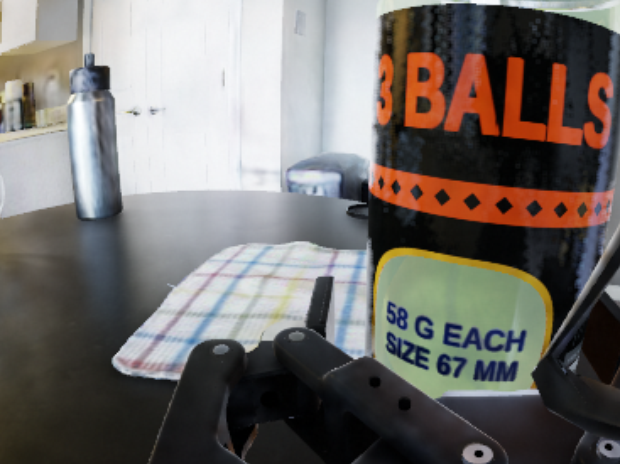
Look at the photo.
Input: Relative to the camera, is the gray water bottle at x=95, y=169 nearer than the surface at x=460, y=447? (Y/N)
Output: N
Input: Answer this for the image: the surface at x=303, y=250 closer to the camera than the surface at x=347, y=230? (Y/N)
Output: Y
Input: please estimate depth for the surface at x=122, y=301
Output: around 16.6 inches
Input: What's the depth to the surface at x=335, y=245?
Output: around 22.4 inches
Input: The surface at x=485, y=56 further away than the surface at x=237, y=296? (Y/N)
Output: N
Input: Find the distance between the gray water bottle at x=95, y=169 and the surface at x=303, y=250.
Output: around 16.4 inches
